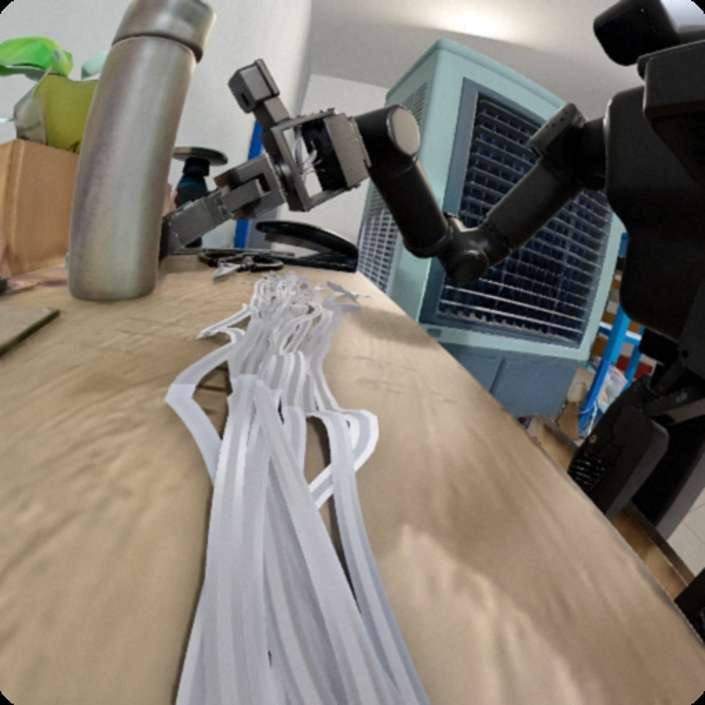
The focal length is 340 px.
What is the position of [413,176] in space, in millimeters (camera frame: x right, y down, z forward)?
(82, -234, 403)

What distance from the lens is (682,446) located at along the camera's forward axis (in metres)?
0.302

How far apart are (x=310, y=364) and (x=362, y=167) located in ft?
1.033

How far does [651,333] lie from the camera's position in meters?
0.360

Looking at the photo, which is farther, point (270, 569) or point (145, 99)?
point (145, 99)

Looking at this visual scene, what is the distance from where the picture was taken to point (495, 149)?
3.240 ft

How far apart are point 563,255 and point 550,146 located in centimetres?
111.2

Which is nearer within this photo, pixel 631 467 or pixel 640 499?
pixel 631 467

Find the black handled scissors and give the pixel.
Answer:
(248, 265)

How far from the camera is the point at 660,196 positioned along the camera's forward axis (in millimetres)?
232

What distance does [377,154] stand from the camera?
37.2 cm

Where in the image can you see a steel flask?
[114,270]

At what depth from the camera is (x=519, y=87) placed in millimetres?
924

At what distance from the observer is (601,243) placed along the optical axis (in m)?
1.199

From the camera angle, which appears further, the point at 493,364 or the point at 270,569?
the point at 493,364

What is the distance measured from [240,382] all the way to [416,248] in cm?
47.5

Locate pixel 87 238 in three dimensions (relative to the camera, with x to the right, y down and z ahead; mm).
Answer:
(-141, -60, 133)

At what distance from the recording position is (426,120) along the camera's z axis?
0.948 metres

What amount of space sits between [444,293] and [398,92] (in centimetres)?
100.1
